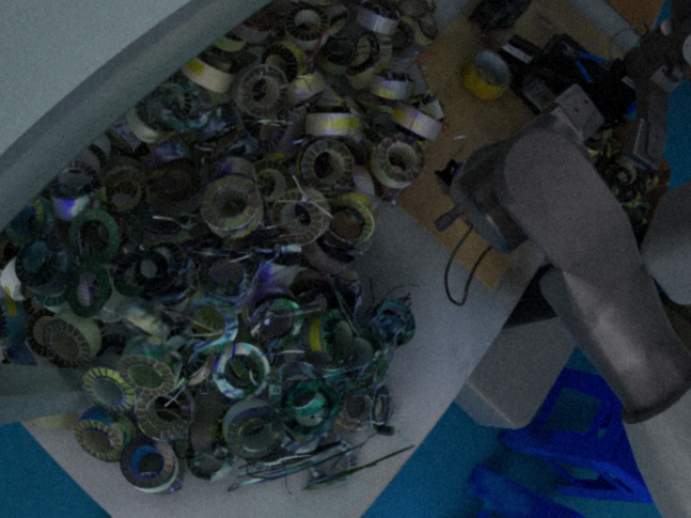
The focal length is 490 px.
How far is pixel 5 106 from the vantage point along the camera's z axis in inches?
7.13

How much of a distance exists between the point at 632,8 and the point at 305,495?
57.54 inches

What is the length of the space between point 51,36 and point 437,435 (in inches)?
58.78

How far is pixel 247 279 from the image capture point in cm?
53.5

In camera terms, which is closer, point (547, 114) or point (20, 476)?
point (547, 114)

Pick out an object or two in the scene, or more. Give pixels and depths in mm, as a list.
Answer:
- black fan [508,10]: 877 mm

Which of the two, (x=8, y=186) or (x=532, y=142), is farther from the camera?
(x=532, y=142)

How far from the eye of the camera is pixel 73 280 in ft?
1.616

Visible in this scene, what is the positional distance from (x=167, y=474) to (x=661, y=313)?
504mm

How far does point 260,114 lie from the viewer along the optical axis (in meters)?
0.594

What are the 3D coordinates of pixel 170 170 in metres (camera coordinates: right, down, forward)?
(-0.209, -0.107, 0.557)

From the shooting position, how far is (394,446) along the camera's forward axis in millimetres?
671

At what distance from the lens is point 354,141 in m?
0.650

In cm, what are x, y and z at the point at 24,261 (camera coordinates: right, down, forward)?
(-35.8, 0.3, 46.6)

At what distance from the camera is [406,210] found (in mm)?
762

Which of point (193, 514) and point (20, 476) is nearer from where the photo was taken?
point (193, 514)

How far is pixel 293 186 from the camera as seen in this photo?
0.678m

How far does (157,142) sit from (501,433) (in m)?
1.402
